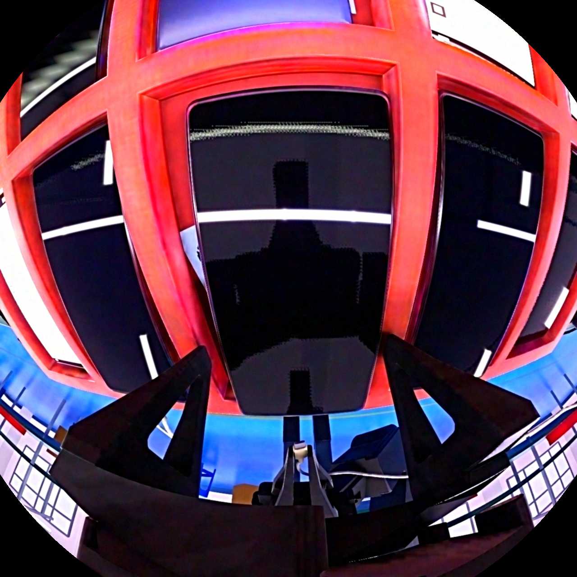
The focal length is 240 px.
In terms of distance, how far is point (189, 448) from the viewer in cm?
7.9

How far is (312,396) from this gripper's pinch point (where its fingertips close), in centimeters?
3.2

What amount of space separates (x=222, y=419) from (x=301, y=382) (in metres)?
1.90

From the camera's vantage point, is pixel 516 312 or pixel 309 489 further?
pixel 309 489

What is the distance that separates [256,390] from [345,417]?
1.83m

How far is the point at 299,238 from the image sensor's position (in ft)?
0.28

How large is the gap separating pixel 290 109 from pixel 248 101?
0.050 ft

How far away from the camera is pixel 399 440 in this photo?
0.36 meters

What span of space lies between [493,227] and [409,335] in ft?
0.23

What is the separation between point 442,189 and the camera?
7.6 centimetres

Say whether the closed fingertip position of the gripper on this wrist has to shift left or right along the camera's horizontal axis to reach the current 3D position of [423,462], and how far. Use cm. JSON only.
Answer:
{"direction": "right", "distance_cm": 4.8}

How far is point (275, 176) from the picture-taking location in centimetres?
7.6

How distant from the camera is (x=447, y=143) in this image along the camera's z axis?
0.07 metres

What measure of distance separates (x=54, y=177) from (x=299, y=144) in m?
0.12

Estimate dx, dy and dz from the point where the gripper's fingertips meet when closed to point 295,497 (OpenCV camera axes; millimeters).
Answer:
(3, 167, 51)

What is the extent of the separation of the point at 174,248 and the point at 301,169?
0.202ft

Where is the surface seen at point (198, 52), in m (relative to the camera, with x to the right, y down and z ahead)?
(-0.030, -0.079, 0.047)

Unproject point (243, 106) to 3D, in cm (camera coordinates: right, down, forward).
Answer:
(-1.6, -6.4, 6.4)

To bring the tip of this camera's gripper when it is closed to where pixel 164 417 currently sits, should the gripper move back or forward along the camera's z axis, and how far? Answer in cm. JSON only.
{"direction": "forward", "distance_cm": 3.6}

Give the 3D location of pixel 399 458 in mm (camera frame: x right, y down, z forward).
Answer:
(202, 311, 321)

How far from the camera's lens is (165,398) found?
68 millimetres

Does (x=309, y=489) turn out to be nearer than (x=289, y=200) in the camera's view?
No

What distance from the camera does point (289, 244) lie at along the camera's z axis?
0.09m

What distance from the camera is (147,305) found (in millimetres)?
99

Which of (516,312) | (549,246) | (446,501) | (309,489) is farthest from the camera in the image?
(309,489)

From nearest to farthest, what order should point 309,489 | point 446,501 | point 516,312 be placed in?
point 446,501, point 516,312, point 309,489

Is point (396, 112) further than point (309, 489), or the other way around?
point (309, 489)
